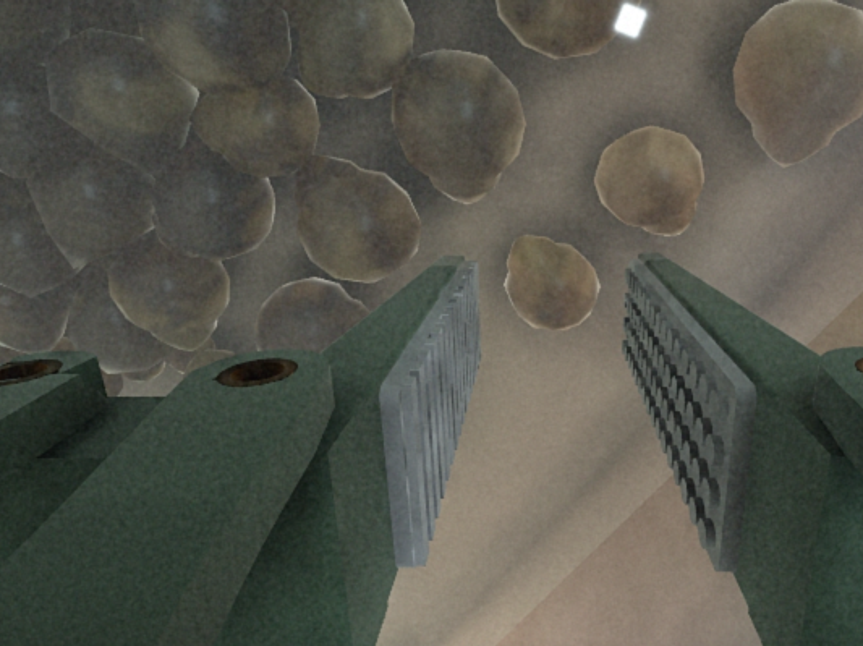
Relative to the camera, the point at [525, 637] sits at a depth of 7.4 inches.
In the plane at right angles to the fingers, the tool must move to align with the point at [564, 638] by 0.2 inches to the right and 4.1 inches down.
To be in line with the point at [645, 509], the fingertips should slide 1.1 inches to the right.
The z-distance from the camera to the point at [645, 509] is 6.2 inches.
